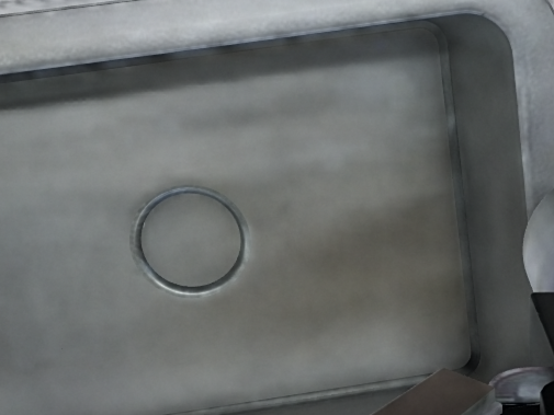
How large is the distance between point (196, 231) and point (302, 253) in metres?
0.040

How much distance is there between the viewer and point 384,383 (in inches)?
13.26

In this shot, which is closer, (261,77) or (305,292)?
(261,77)

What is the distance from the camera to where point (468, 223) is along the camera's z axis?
311 millimetres

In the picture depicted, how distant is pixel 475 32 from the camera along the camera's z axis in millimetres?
255

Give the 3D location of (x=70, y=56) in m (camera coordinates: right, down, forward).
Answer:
(-0.055, -0.041, 0.236)

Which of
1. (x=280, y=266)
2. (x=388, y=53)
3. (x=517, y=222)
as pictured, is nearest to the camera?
(x=517, y=222)

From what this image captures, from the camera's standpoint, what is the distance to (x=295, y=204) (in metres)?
0.316

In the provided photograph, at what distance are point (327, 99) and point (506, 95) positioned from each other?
7.9 cm

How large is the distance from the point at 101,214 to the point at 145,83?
51 millimetres

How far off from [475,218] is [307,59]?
0.273ft

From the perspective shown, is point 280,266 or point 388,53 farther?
point 280,266

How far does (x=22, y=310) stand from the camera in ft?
1.092

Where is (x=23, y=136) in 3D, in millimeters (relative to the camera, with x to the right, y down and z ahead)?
(-89, -26, 313)

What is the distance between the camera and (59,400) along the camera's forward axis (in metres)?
0.344

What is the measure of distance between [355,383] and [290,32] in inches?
6.35

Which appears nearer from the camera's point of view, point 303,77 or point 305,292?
point 303,77

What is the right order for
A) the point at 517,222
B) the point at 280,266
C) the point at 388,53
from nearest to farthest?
1. the point at 517,222
2. the point at 388,53
3. the point at 280,266

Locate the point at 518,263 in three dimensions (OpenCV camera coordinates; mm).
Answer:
(76, 18, 262)

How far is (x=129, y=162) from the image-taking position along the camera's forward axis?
314mm

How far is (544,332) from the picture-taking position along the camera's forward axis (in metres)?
0.142

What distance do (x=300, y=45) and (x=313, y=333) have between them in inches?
4.38

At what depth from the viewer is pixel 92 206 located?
12.58 inches
